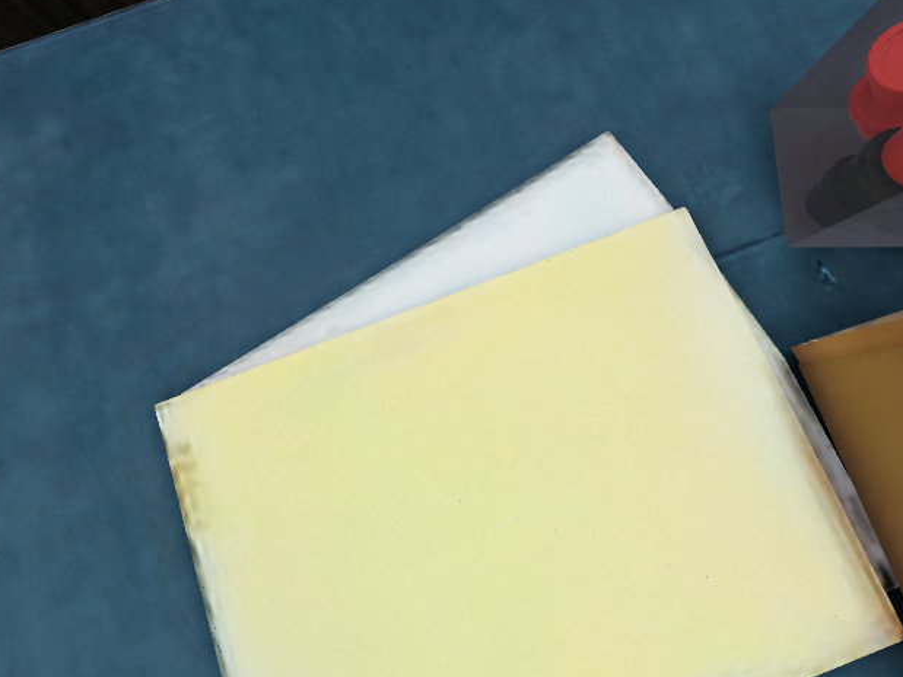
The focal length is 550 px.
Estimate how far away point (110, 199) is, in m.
0.325
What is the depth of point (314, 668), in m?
0.253
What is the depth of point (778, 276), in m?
0.287
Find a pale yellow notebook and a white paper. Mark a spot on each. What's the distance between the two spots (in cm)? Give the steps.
Pale yellow notebook: pixel (638, 439), depth ≈ 26.6 cm
White paper: pixel (432, 272), depth ≈ 29.8 cm
Offset in the image plane ≈ 12.9 cm
Depth offset = 29.8 − 26.6 = 3.2 cm
Straight-line distance = √(offset in the image plane² + depth offset²) = √(12.9² + 3.2²) = 13.3 cm
